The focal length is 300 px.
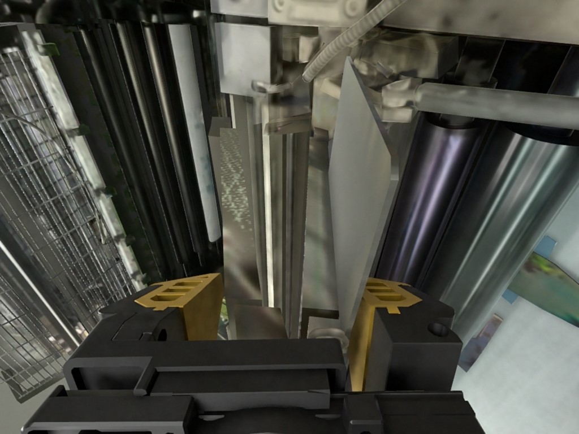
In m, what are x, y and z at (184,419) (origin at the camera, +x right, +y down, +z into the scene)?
(-0.021, 0.041, 0.062)

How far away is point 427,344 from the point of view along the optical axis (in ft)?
0.28

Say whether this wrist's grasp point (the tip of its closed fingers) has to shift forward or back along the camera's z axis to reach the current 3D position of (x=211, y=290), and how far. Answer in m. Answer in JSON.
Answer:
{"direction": "back", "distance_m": 0.025}

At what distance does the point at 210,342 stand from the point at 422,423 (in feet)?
0.17

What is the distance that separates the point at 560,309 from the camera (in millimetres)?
333

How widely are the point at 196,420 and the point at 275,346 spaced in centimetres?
2.3

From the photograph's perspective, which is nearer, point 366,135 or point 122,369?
point 122,369

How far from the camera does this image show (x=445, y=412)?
6.8cm

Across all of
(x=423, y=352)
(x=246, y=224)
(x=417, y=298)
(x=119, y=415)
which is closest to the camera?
(x=119, y=415)

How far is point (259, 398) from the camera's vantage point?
0.221 ft

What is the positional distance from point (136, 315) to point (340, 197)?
10.3 centimetres

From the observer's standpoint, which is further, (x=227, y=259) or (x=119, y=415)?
(x=227, y=259)

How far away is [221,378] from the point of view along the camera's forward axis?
70 millimetres

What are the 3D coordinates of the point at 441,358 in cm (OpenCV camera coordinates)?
(4.4, 4.1, 8.7)

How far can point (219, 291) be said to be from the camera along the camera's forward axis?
0.15 m

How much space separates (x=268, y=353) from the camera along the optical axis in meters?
0.07

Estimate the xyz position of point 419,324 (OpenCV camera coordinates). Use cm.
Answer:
(3.9, 3.3, 9.2)

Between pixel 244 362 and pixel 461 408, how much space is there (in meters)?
0.05

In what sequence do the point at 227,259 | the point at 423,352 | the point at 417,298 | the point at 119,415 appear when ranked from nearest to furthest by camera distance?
the point at 119,415
the point at 423,352
the point at 417,298
the point at 227,259

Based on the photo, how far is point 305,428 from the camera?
64 millimetres

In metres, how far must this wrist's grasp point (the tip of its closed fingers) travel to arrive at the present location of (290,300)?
0.46

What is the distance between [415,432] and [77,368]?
0.08 m

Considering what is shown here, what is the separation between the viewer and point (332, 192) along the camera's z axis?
18.8 centimetres

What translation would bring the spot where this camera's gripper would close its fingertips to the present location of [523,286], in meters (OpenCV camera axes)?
(0.283, 0.046, 0.196)

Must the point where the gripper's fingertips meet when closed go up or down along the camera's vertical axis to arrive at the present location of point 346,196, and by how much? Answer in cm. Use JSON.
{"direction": "up", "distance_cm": 4.7}

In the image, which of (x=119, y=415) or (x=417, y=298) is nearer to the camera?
(x=119, y=415)

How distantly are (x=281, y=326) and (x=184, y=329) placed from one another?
0.133ft
